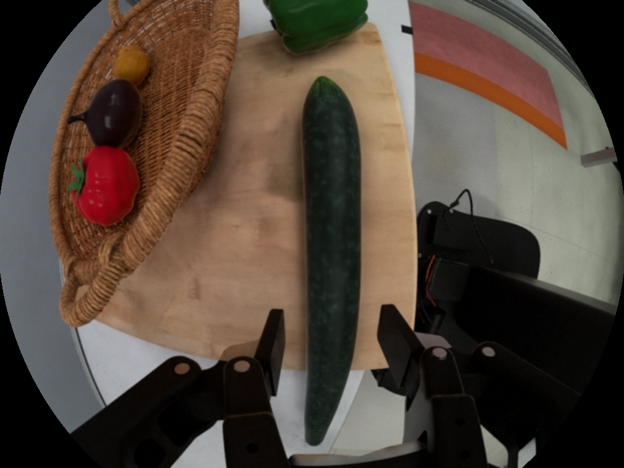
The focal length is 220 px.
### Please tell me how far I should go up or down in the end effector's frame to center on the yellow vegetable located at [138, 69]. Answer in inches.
9.1 in up.

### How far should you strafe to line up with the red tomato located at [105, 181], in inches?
7.5 in to the left.

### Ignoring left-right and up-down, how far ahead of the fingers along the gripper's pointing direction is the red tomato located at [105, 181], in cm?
3.6 cm.

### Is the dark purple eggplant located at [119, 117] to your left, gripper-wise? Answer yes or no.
Yes.

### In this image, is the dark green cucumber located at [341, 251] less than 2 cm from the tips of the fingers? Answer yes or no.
No.

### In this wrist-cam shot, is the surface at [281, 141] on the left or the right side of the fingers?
Left.

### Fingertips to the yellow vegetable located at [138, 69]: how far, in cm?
33.0 cm.

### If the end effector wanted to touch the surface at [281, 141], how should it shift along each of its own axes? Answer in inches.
1.4 in to the left, 4.3 in up and 3.3 in forward.

